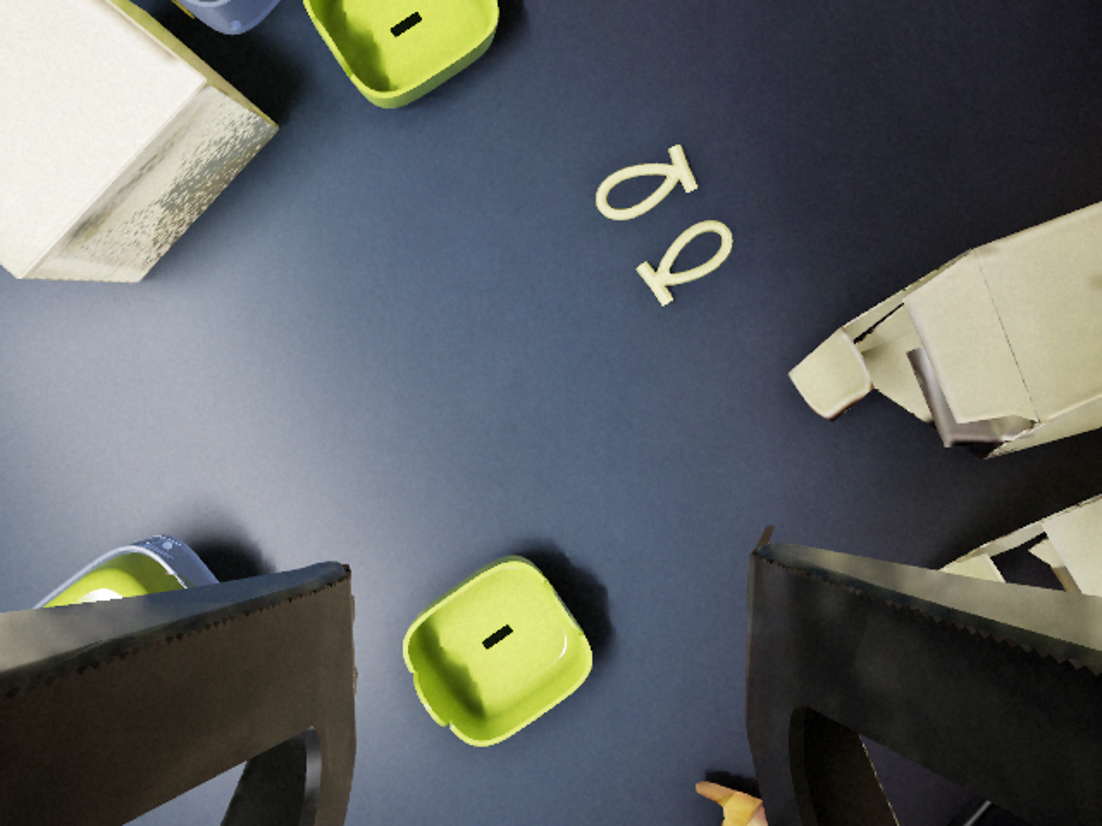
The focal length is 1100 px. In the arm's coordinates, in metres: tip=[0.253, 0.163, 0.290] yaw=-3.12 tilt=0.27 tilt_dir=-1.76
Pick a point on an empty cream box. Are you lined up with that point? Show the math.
Empty cream box: pixel (1015, 357)
Going straight down, the gripper lands at: (508, 446)
Offset right in the picture ≈ 0.128 m
Offset up in the picture ≈ 0.025 m
Picture right, in the arm's axes = (cos(yaw), sin(yaw)) = (cos(-3.12), sin(-3.12)) = (-1.000, -0.022)
Picture up, in the arm's axes = (-sin(yaw), cos(yaw)) = (0.022, -1.000)
Move = offset right × picture right + offset up × picture up = 0.128 × (-1.000, -0.022) + 0.025 × (0.022, -1.000) = (-0.127, -0.028) m
Target = tip + move = (0.253, 0.163) + (-0.127, -0.028) = (0.126, 0.135) m
Length of the move = √((-0.127)² + (-0.028)²) = 0.130 m
Lined up (within 0.02 m)? 0.130 ≥ 0.02, so no
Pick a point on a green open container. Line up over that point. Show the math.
Green open container: pixel (505, 666)
Going straight down, the gripper lands at: (508, 446)
Offset right in the picture ≈ -0.001 m
Offset up in the picture ≈ -0.065 m
Picture right, in the arm's axes = (cos(yaw), sin(yaw)) = (cos(-3.12), sin(-3.12)) = (-1.000, -0.022)
Picture up, in the arm's axes = (-sin(yaw), cos(yaw)) = (0.022, -1.000)
Move = offset right × picture right + offset up × picture up = -0.001 × (-1.000, -0.022) + (-0.065) × (0.022, -1.000) = (0.000, 0.065) m
Target = tip + move = (0.253, 0.163) + (0.000, 0.065) = (0.253, 0.228) m
Length of the move = √(0.000² + 0.065²) = 0.065 m
Already lined up (within 0.02 m)? 0.065 ≥ 0.02, so no
